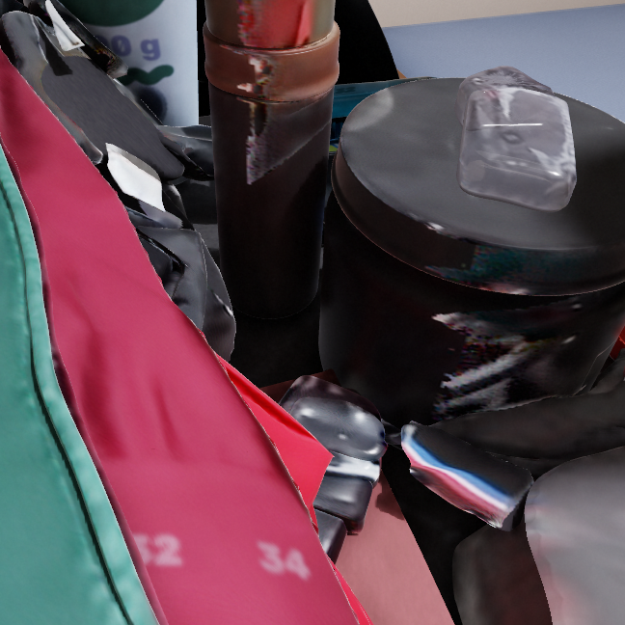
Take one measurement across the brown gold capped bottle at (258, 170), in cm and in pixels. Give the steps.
Physical span ≈ 5.1 cm
Endpoints: (214, 170), (327, 170)
Span in pixels = 327 − 214 = 113 px
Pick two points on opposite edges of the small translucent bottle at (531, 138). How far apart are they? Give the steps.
Physical span ≈ 3.7 cm
Endpoints: (460, 141), (572, 137)
Span in pixels = √((572 − 460)² + (141 − 137)²) = 112 px
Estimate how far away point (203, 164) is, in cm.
34.2
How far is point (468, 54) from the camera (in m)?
1.997
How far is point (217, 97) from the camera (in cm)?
23.1
